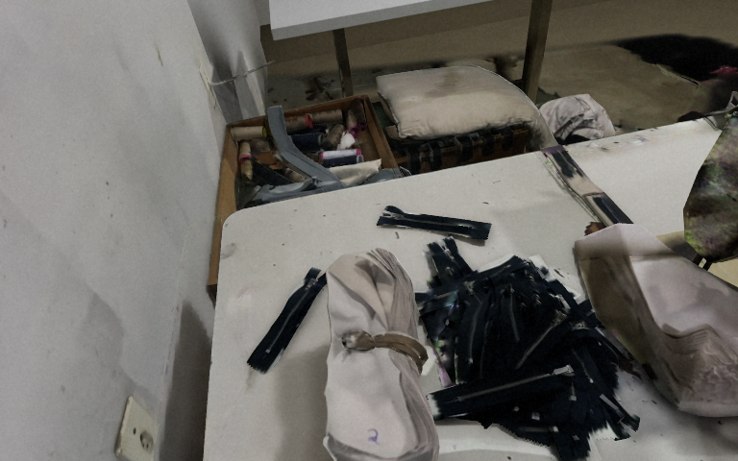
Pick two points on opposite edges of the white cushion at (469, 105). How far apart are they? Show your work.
Actual span ~ 45.1 cm
Edges: (379, 99), (538, 111)
Apparent span = sqrt((538 - 379)**2 + (111 - 99)**2) = 159 px
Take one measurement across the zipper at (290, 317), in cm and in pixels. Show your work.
Actual span ~ 13.8 cm
Edges: (256, 370), (317, 278)
Apparent span = sqrt((317 - 256)**2 + (370 - 278)**2) = 110 px
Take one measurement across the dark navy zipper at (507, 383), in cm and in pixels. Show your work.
Actual span ~ 3.0 cm
Edges: (505, 372), (512, 403)
Apparent span = sqrt((512 - 505)**2 + (403 - 372)**2) = 32 px
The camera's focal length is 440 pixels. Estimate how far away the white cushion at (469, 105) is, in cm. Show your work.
Depth = focal length * actual span / apparent span = 440 * 45.1 / 159 = 124.8 cm
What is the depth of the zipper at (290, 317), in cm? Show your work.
Depth = focal length * actual span / apparent span = 440 * 13.8 / 110 = 55.2 cm
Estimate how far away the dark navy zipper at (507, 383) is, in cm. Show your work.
Depth = focal length * actual span / apparent span = 440 * 3.0 / 32 = 41.2 cm
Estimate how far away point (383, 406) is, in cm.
36.8
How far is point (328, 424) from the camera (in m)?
0.342
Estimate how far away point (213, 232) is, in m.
0.995
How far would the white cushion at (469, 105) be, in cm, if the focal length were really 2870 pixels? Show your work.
Depth = focal length * actual span / apparent span = 2870 * 45.1 / 159 = 814.1 cm
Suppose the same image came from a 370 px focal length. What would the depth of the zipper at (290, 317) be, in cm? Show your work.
Depth = focal length * actual span / apparent span = 370 * 13.8 / 110 = 46.4 cm
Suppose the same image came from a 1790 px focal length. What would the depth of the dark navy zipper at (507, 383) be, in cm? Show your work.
Depth = focal length * actual span / apparent span = 1790 * 3.0 / 32 = 167.8 cm
